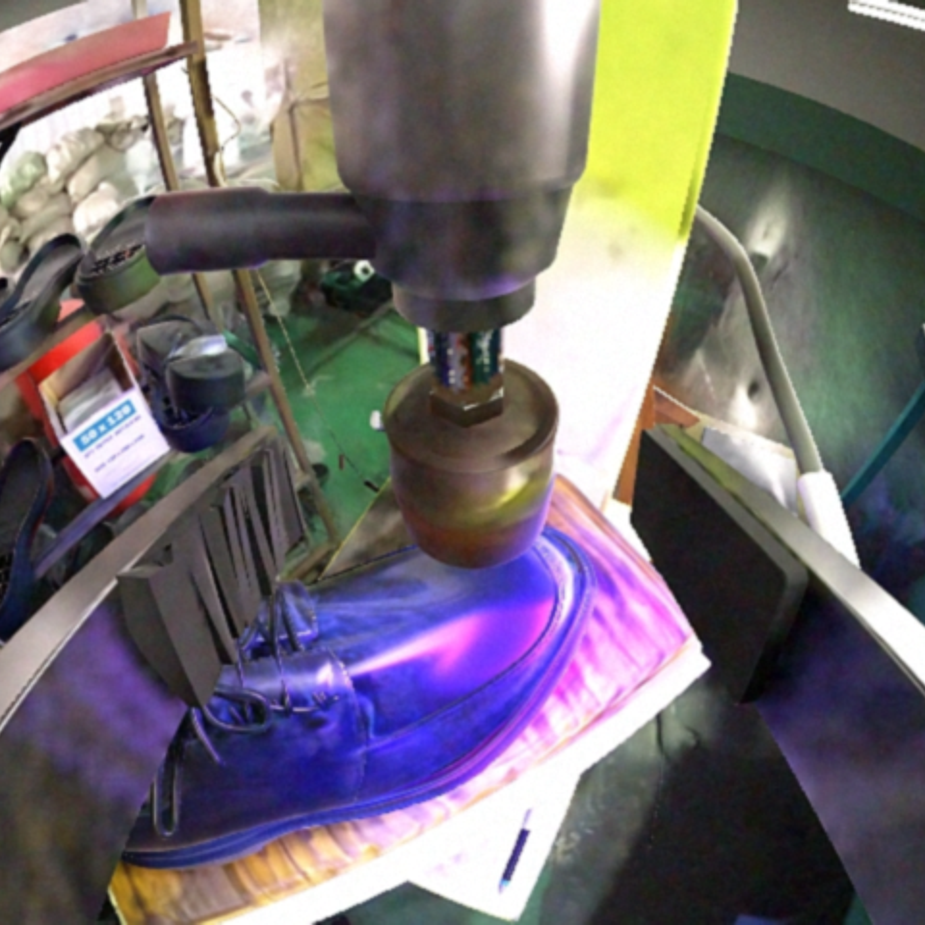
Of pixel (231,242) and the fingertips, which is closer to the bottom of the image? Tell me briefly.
The fingertips are nearer the bottom of the image than pixel (231,242).
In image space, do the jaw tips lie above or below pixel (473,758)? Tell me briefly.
The jaw tips appear above pixel (473,758) in the camera image.
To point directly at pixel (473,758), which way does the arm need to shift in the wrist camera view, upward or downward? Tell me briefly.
In the picture, down.
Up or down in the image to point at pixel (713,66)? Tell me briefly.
Up, toward pixel (713,66).
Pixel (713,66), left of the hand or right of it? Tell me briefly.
Right!
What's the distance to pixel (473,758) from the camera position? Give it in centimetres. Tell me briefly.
That's 19.0 cm.
